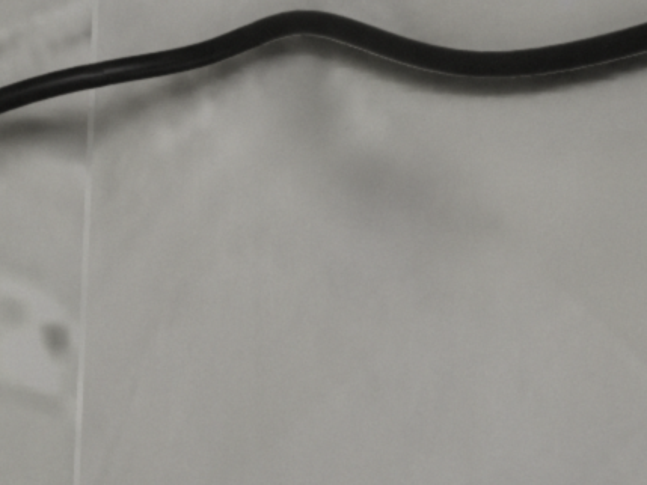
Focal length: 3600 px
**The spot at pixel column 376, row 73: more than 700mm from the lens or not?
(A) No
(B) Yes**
B

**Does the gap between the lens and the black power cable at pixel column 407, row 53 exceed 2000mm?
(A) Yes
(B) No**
B

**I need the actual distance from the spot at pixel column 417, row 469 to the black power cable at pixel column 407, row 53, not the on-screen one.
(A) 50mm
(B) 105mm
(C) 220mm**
B

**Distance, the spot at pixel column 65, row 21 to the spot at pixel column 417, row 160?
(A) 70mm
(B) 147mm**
B

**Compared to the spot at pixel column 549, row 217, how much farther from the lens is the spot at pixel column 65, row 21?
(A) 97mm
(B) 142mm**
B

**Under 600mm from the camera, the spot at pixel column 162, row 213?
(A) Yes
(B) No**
B

